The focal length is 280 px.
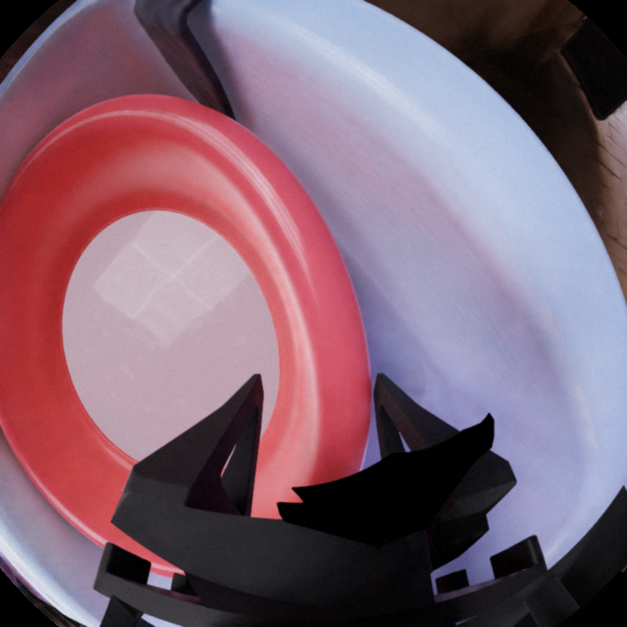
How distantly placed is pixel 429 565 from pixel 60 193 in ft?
0.998

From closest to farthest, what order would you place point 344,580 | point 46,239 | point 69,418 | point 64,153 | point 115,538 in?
point 344,580
point 64,153
point 115,538
point 46,239
point 69,418

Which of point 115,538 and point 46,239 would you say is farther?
point 46,239

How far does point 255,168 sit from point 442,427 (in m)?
0.116

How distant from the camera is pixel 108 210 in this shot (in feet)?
0.649

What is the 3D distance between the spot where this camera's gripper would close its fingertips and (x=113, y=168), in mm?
212

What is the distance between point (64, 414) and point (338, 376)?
1.066 feet

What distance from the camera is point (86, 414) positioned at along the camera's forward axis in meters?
0.231

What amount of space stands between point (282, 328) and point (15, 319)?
0.289 metres

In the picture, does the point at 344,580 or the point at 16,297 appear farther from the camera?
the point at 16,297

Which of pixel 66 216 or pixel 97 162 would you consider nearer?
pixel 97 162

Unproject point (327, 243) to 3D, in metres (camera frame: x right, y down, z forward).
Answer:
(0.005, -0.027, 0.105)

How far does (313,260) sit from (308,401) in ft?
0.254

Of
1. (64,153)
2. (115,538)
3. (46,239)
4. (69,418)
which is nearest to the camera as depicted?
(64,153)

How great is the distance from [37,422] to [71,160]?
10.38 inches

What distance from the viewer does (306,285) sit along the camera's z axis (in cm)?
10.6

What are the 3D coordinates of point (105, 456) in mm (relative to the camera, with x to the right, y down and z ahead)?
(-233, 161, 222)

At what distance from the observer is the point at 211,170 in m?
0.119

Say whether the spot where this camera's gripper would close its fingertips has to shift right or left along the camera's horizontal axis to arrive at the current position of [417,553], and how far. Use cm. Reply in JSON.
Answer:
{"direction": "right", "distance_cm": 1.8}

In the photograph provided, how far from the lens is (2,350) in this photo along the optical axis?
0.509ft

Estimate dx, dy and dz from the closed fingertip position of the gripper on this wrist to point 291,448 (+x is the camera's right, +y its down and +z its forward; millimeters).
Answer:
(-18, 58, 46)

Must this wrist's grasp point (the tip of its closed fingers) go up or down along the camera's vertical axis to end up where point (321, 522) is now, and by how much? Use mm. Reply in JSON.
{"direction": "up", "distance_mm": 20}

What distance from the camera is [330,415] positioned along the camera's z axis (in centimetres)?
11.1

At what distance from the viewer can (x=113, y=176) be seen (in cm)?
16.3

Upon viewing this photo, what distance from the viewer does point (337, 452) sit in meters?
0.111

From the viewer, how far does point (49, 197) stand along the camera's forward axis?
0.146 meters

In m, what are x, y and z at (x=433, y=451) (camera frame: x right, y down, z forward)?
(0.007, 0.008, 0.014)
